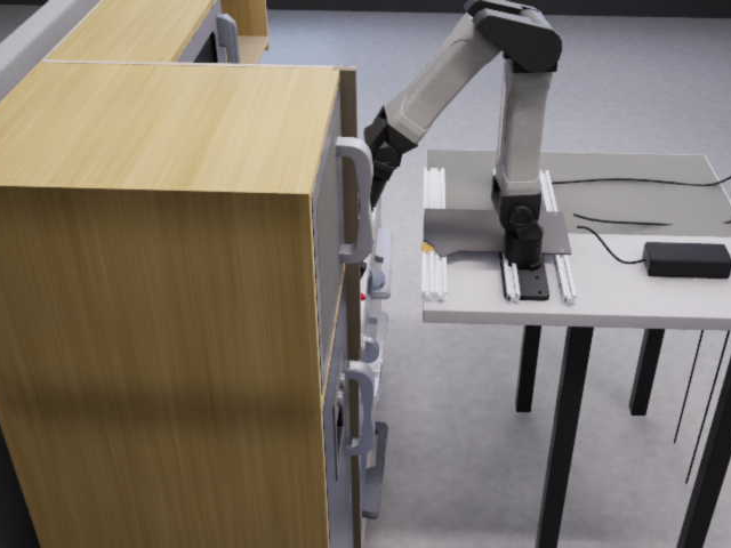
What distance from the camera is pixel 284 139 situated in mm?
937

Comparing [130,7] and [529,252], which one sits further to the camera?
[529,252]

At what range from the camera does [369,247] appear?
115.5cm

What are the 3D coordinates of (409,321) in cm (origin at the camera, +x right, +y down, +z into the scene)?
(11.8, 12.7, 240.5)

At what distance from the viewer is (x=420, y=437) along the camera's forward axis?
2045mm

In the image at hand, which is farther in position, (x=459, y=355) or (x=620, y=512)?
(x=459, y=355)

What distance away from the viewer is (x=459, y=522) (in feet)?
6.048

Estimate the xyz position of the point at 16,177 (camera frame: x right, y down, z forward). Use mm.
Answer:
(-337, -93, 874)

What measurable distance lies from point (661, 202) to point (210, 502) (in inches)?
38.42

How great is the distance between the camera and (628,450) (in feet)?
6.569

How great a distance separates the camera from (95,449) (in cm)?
105.8

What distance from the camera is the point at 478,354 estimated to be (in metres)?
2.287

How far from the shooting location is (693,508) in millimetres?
1607

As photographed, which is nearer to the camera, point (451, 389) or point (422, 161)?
point (451, 389)

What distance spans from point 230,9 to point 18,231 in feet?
3.279

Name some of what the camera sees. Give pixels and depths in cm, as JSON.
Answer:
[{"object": "power supply", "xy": [714, 259], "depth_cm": 139.3}]

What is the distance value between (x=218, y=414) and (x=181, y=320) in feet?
0.445

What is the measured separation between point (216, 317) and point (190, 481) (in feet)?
0.836
